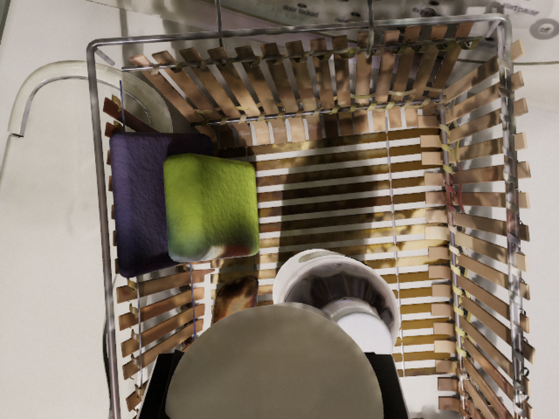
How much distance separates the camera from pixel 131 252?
1.196ft

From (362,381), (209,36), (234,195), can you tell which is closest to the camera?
(362,381)

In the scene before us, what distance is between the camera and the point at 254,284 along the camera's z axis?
42.1cm

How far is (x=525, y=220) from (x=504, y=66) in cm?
14.5

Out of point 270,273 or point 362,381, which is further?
point 270,273

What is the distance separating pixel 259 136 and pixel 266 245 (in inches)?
3.23

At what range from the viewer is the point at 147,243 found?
37.6 centimetres

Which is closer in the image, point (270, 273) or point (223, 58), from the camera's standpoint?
point (223, 58)

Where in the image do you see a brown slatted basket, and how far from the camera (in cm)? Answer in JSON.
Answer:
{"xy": [430, 126], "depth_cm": 45.9}

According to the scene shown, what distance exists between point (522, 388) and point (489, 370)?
0.143ft

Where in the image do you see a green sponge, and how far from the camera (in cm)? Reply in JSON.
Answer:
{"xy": [199, 208], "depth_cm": 37.5}

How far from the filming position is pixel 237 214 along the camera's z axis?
41.4 cm

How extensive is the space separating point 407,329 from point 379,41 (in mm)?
213

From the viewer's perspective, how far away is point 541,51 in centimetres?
41.4

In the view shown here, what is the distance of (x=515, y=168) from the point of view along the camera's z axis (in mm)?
365

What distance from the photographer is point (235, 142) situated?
18.08 inches

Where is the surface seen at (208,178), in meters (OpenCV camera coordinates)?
(-0.045, -0.020, 0.385)

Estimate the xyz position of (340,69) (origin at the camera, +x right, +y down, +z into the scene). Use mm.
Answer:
(40, -92, 398)

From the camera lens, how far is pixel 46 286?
1.456 feet
